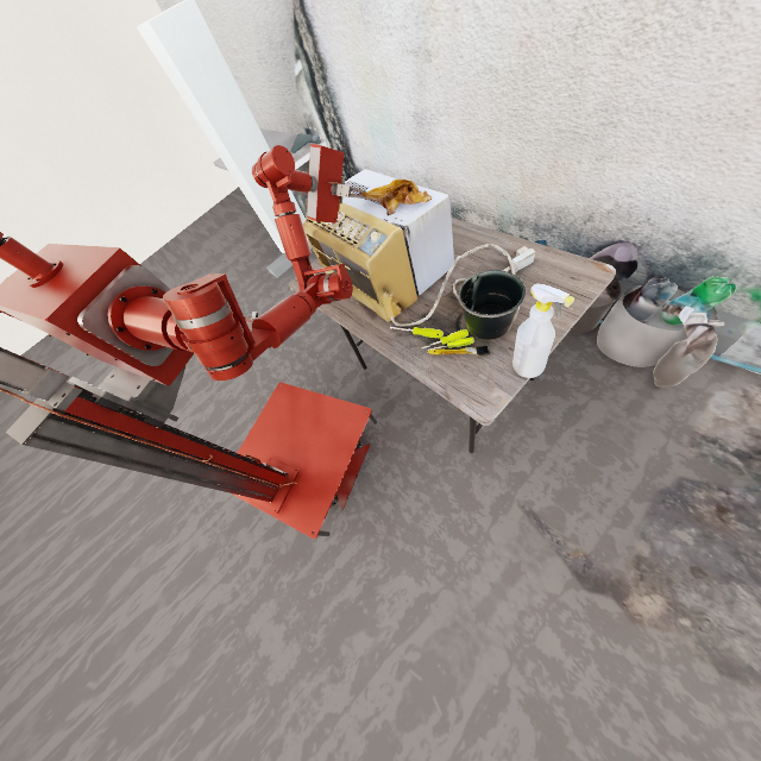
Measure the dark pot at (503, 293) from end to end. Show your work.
Physical size ≈ 19.0 cm
Opposite edges: (492, 270), (492, 338)
Size in the image = 338 - 270 = 68 px
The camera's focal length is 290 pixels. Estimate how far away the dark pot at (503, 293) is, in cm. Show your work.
Depth = focal length · physical size / size in the image = 290 · 19.0 / 68 = 81.0 cm
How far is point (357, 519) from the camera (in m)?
1.38
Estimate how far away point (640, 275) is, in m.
1.32
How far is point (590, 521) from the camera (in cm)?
113.8
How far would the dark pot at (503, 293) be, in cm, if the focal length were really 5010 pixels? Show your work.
Depth = focal length · physical size / size in the image = 5010 · 19.0 / 68 = 1399.9 cm
